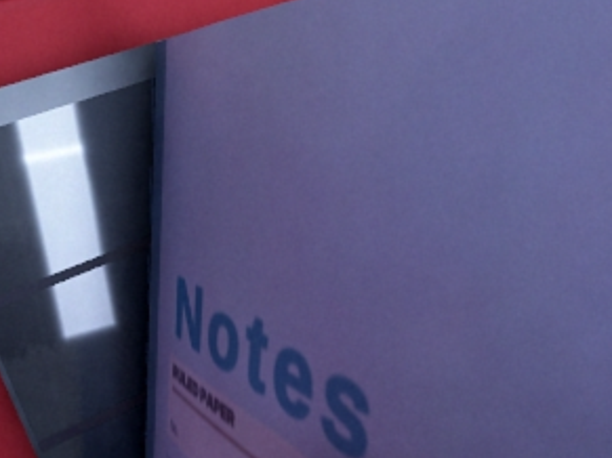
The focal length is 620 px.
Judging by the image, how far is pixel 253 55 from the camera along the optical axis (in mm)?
128

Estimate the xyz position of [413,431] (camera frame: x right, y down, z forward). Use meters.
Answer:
(0.015, 0.030, 0.093)

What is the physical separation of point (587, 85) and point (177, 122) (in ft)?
0.344

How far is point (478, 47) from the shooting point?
3.36 inches

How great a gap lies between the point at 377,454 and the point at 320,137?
0.054 m

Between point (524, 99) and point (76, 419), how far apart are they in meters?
0.144

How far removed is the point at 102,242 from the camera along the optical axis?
6.53 inches

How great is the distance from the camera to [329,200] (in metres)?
0.110

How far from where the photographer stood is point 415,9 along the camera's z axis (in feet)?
0.309

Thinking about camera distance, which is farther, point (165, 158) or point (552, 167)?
point (165, 158)

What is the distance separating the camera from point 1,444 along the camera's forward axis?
16.2 centimetres

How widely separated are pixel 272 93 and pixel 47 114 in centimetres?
6.8

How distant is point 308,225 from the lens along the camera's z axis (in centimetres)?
11.4

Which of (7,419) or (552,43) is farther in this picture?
(7,419)

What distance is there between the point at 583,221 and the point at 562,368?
0.054ft

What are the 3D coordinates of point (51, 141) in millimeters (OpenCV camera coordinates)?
(-67, -23, 156)

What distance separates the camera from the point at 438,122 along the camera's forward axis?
0.090m

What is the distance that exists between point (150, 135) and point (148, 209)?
0.068ft

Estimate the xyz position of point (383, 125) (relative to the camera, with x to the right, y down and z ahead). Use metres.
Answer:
(0.011, -0.016, 0.099)

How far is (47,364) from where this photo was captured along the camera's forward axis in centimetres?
16.1
